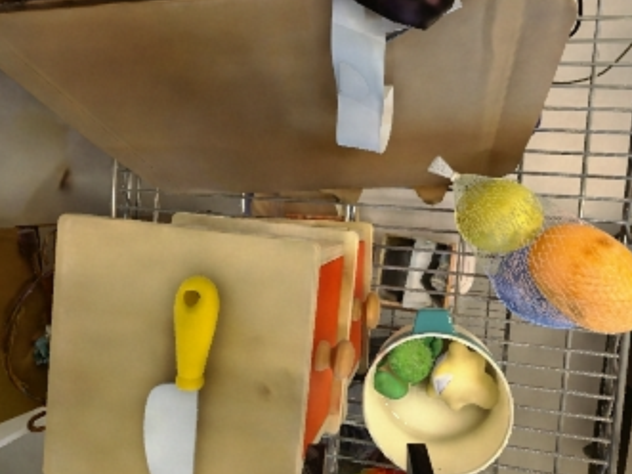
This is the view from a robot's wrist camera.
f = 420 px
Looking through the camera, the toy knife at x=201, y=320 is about 0.21 meters away.
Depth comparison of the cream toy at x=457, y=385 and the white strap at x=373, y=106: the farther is the cream toy.
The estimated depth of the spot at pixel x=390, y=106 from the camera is 0.27 meters.
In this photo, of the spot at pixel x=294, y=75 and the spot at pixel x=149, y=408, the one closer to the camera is the spot at pixel x=149, y=408.
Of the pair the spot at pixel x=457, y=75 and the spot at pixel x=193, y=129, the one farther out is the spot at pixel x=193, y=129.
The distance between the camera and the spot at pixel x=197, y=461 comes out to 0.23 meters.
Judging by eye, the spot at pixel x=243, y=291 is 0.22 meters from the camera.
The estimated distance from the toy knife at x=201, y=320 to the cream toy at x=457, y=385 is 0.26 meters.
